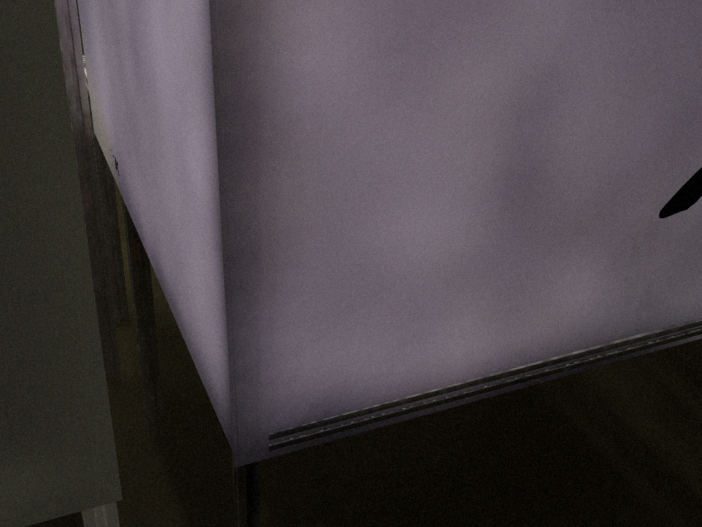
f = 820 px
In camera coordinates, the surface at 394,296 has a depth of 97.6 cm.
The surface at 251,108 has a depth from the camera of 77.2 cm.
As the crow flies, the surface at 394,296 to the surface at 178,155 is 31.3 cm.
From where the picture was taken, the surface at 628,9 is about 89.3 cm away.
